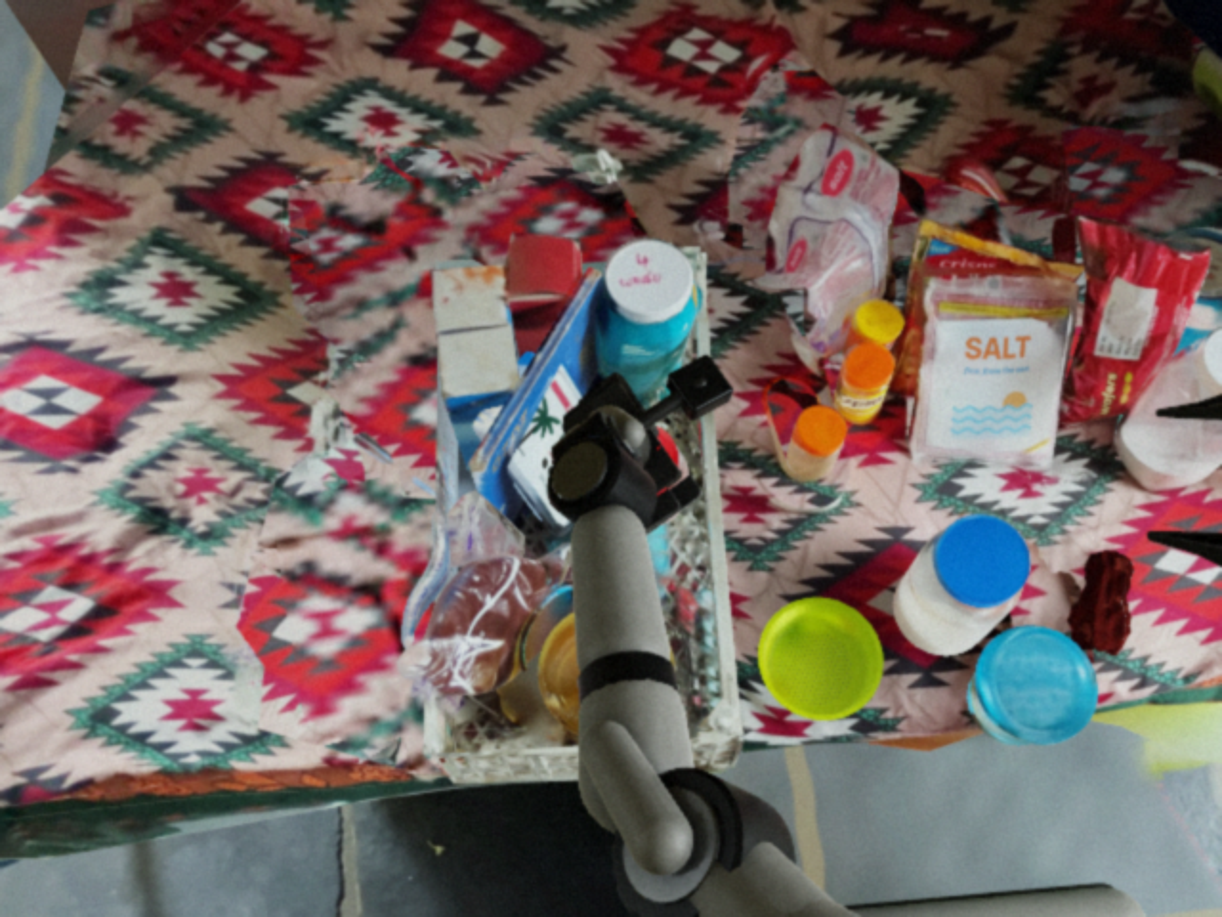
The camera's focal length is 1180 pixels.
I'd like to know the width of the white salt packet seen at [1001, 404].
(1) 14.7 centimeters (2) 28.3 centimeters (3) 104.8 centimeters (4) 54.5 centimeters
1
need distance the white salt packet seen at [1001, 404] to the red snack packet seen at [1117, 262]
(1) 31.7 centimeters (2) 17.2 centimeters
2
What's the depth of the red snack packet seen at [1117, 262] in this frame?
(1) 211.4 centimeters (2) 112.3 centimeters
2
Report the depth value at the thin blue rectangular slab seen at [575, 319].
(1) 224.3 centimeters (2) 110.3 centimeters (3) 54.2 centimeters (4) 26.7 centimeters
2
